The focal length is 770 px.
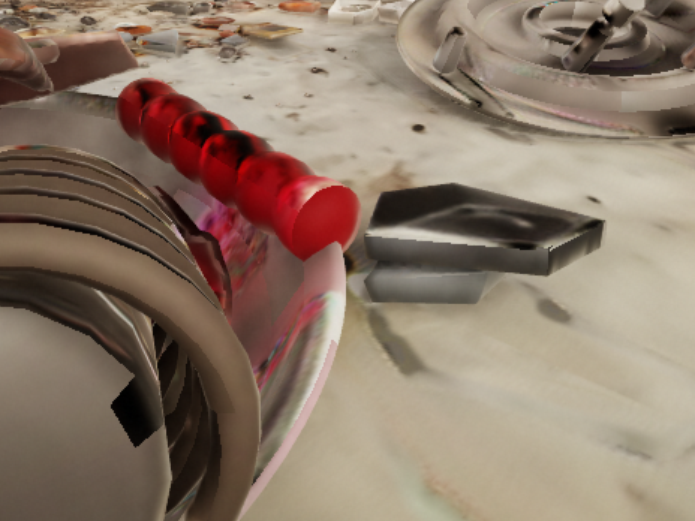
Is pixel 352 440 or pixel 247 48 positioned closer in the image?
pixel 352 440

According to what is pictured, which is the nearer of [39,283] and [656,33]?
[39,283]

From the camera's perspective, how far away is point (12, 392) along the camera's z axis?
0.222 feet

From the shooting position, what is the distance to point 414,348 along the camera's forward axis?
0.179 m

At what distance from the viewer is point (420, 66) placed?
1.086ft

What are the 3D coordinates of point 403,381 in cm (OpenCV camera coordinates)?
(1.2, 2.6, 16.8)

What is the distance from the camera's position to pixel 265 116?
31.7 centimetres

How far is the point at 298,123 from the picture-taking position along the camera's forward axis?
1.015 ft

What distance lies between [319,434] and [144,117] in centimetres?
9.6

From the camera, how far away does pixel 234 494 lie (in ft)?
0.279

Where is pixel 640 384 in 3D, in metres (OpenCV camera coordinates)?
(0.064, 0.027, 0.167)

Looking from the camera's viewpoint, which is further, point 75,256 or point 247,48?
point 247,48

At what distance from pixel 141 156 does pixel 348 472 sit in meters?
0.125

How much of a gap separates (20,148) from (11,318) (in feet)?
0.220

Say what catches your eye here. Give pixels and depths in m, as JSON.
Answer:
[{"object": "round metal disc", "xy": [477, 41], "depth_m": 0.330}, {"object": "red ribbed grip", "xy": [222, 156], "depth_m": 0.174}, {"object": "dark grey fragment", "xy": [433, 262], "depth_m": 0.185}, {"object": "dark brown jagged casing", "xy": [24, 65], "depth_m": 0.142}]

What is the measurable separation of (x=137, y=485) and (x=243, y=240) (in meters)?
0.122

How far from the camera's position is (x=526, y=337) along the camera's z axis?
18.2 cm

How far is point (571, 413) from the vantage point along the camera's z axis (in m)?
0.159
